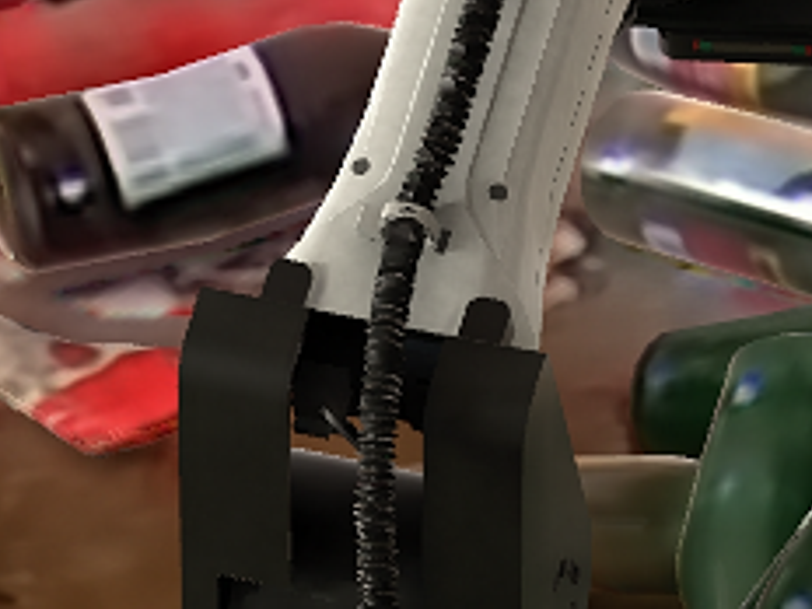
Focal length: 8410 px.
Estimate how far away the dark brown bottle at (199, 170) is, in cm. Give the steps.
Real size: about 6.6 cm
Edges: (173, 70), (217, 237)
Apparent size = sqrt((217 - 173)^2 + (237 - 70)^2) = 173 px
Distance = focal length * real size / apparent size = 8410 * 6.6 / 173 = 320.8 cm
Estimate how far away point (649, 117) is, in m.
3.207
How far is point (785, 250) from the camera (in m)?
3.147
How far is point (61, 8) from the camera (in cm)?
327.7
